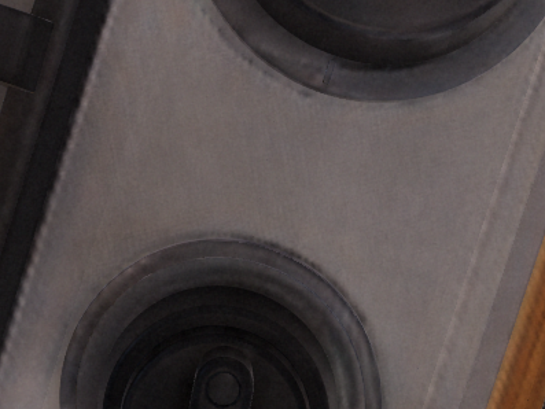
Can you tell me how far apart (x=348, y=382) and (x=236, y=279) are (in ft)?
0.075

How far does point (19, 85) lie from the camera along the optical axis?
107 mm

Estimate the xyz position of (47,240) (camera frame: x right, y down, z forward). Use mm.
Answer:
(-35, 6, 124)

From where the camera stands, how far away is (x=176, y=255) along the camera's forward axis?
0.122 meters

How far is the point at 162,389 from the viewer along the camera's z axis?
0.110m

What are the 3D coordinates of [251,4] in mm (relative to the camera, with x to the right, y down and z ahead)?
(-3, -30, 121)

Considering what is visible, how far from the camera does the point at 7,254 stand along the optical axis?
11.6 centimetres

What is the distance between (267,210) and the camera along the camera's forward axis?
124 millimetres

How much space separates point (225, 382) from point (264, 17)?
5.4 centimetres

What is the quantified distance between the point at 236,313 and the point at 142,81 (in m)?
0.038

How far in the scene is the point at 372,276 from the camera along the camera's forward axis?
4.94 inches

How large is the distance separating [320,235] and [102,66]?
42 millimetres

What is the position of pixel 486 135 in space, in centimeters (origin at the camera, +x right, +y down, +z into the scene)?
(3.3, -1.1, 12.5)

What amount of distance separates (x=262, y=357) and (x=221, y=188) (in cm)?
2.8

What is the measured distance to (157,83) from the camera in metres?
0.123

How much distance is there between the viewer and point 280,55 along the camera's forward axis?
0.398 feet

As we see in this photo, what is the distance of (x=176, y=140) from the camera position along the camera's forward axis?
124 mm

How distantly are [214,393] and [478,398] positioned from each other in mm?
49
